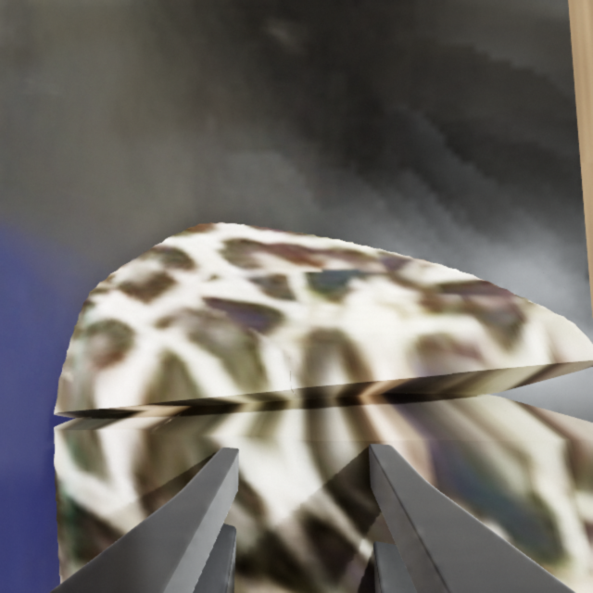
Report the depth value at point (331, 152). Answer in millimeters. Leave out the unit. 187
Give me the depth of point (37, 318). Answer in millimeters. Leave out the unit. 176
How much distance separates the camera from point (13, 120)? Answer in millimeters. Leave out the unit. 197
